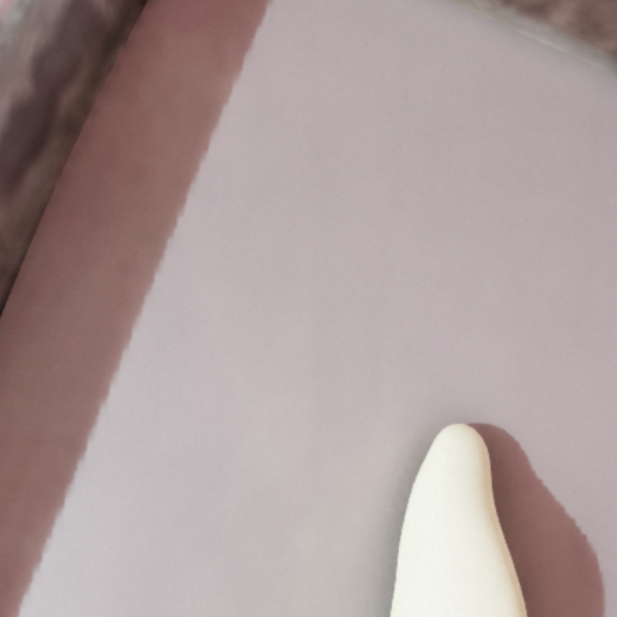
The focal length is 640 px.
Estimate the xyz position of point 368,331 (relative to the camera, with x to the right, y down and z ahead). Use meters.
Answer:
(0.014, 0.006, 0.138)

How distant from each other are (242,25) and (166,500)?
10.6cm

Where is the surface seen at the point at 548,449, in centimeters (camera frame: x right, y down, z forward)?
(5.5, 3.2, 13.5)

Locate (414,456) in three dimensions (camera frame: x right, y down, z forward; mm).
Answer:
(23, 32, 130)

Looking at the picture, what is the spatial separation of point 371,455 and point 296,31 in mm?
100

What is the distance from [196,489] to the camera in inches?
4.78

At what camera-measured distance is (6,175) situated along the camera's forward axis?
12.5 cm

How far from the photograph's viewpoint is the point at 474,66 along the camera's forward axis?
0.547ft

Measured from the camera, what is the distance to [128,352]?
0.128 meters

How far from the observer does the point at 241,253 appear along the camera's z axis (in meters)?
0.139

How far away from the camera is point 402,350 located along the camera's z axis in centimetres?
13.7

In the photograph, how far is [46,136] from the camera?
0.136 meters

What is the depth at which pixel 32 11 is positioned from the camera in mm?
121

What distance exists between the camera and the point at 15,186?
0.424ft
